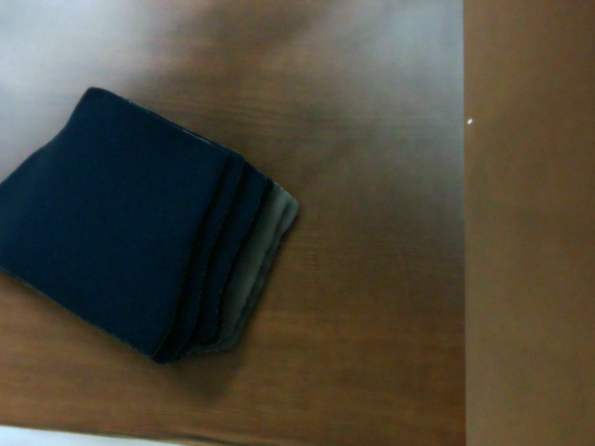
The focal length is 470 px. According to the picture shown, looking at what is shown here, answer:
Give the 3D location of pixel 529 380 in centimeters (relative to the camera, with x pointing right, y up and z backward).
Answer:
(20.7, -14.2, -43.6)

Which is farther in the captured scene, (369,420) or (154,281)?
(369,420)

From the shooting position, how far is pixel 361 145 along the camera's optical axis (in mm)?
625

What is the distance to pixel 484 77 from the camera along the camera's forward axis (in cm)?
59.0

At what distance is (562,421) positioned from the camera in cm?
38.5

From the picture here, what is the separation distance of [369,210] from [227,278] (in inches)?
7.95

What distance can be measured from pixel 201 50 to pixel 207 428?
19.37 inches

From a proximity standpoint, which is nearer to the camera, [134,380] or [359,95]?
[134,380]

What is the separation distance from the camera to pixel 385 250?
59.4cm

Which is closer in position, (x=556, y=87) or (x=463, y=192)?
(x=556, y=87)

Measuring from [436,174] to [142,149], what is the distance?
0.37 metres

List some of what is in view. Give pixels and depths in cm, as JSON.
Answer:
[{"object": "folded dark blue clothes", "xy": [89, 197], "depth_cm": 51.2}]

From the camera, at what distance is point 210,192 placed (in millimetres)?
528

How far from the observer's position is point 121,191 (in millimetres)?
517

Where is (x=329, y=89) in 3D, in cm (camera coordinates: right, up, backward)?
(4.2, 18.3, -64.1)

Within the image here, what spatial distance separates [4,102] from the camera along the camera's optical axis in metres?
0.60

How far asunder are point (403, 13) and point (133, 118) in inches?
16.08

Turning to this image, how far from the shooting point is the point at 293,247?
0.59m
